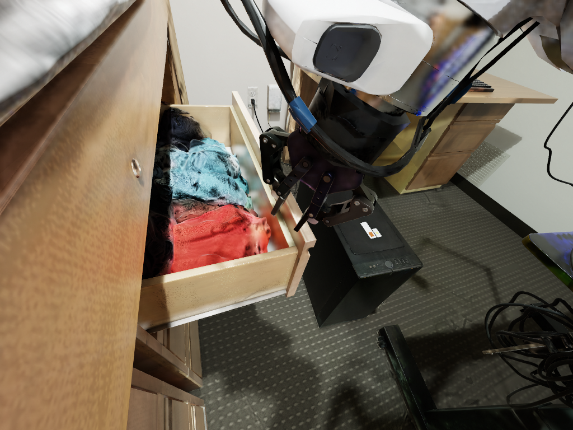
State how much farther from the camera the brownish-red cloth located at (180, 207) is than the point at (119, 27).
25.4 cm.
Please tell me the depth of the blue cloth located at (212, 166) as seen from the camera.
54.4 cm.
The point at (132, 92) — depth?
21.0 cm.
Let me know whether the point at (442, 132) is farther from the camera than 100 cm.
Yes.
